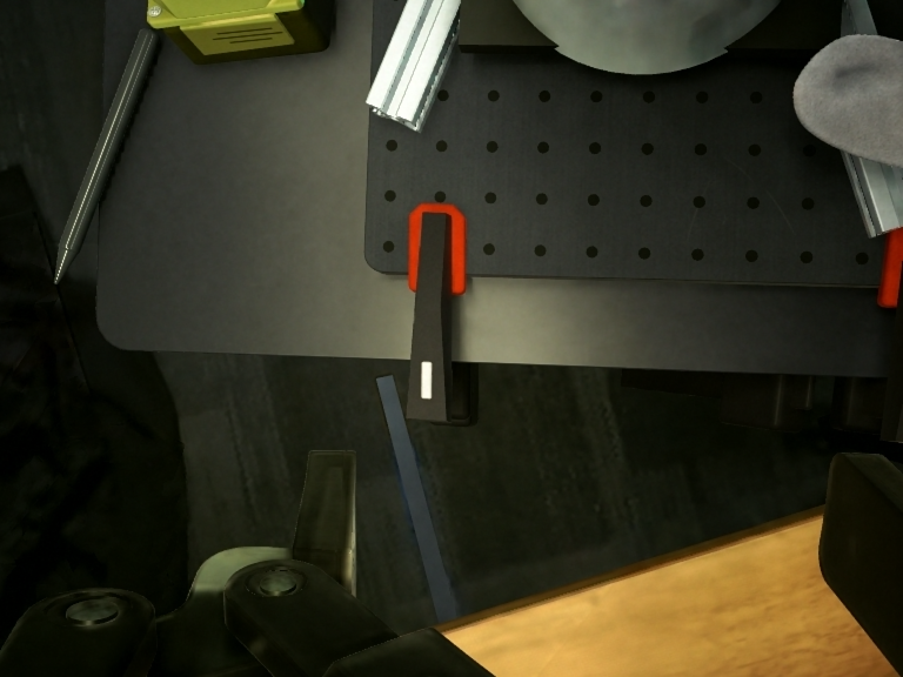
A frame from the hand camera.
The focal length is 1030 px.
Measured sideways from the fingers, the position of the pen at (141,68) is 16.4 cm to the left.
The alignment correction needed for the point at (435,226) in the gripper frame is 1.3 cm to the left and 2.2 cm down.
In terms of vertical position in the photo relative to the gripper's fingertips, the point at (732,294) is further up.
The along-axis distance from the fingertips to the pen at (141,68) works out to 41.3 cm.
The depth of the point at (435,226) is 49.5 cm.
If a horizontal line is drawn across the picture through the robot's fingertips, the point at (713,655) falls below it.
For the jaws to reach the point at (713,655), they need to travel 10.4 cm to the right, 19.3 cm down and 22.7 cm forward.
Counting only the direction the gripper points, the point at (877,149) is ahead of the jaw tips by 25.5 cm.
